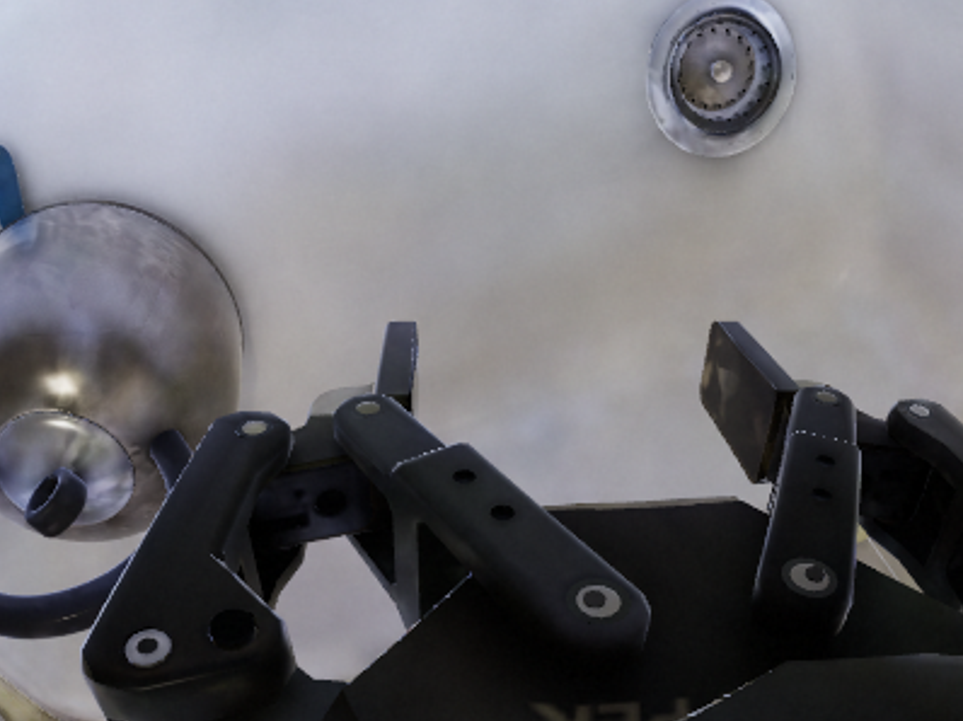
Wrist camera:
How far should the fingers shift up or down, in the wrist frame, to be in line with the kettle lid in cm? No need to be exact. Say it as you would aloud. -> Down by ten centimetres.
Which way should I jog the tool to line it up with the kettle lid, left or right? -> Left.
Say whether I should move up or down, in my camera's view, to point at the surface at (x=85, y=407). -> Down.
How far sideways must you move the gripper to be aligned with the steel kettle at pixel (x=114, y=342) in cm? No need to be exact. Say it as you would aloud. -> Left by eighteen centimetres.
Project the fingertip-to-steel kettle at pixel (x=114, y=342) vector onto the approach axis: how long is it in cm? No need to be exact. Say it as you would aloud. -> Fourteen centimetres.
